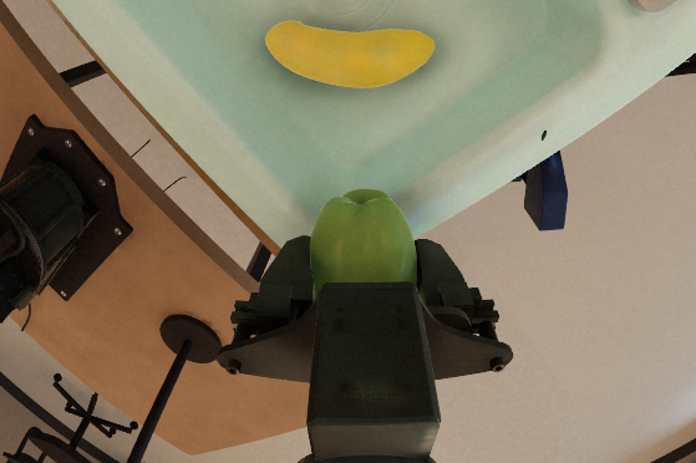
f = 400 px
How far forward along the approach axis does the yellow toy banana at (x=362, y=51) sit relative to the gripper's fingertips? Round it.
4 cm along the approach axis.
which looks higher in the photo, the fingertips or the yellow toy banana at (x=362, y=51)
The yellow toy banana at (x=362, y=51) is higher in the photo.
